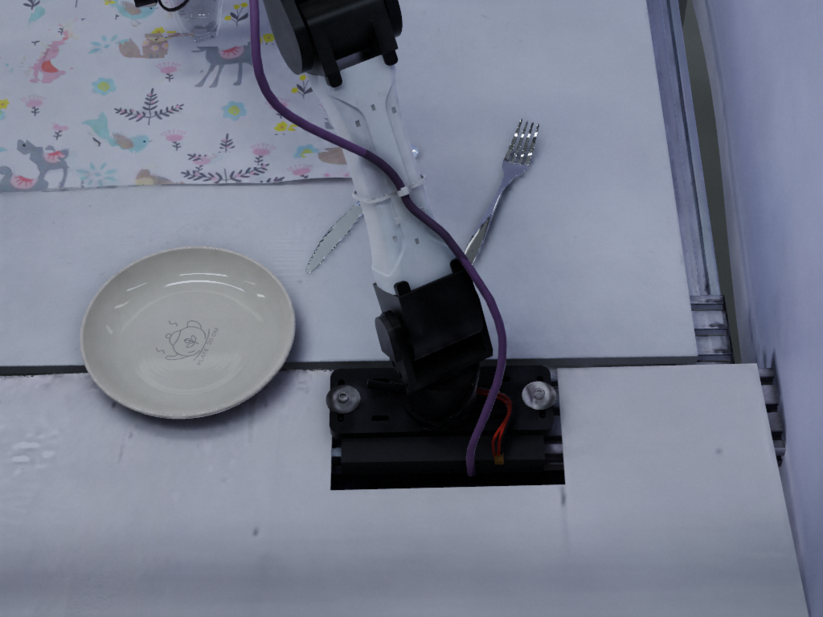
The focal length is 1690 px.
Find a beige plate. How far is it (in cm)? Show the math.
Position in the image: (145, 316)
Opposite edges: (80, 332), (294, 332)
Span in pixels = 294 − 80 = 214 px
True span ≈ 19.9 cm
Distance = focal length × true span ÷ span in pixels = 1690 × 19.9 ÷ 214 = 157.2 cm
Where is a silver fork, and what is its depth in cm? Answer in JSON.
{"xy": [509, 172], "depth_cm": 170.3}
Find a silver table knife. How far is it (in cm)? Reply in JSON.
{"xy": [334, 239], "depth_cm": 165.4}
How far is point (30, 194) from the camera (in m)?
1.698
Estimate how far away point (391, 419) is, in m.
1.506
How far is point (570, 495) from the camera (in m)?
1.478
